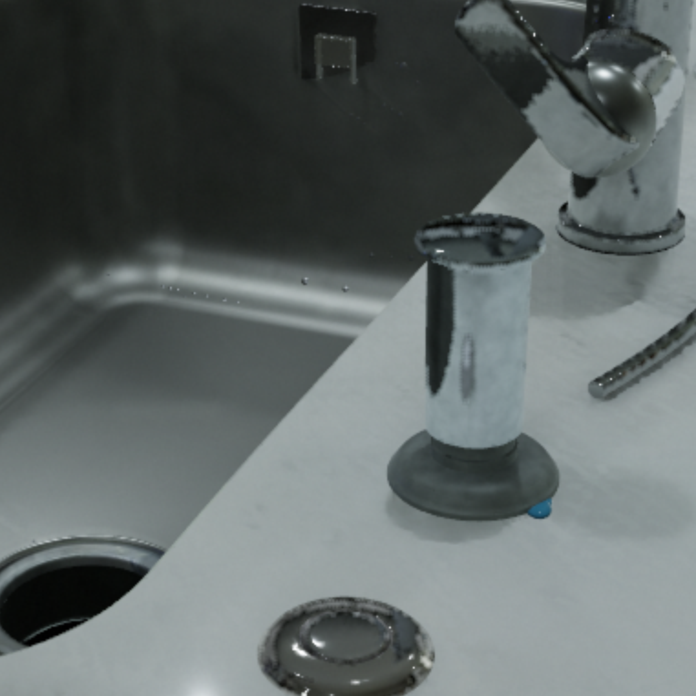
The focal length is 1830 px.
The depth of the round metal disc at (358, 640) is 479 mm.
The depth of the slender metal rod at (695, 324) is 652 mm.
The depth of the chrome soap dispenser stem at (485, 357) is 534 mm.
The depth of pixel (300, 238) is 1223 mm.
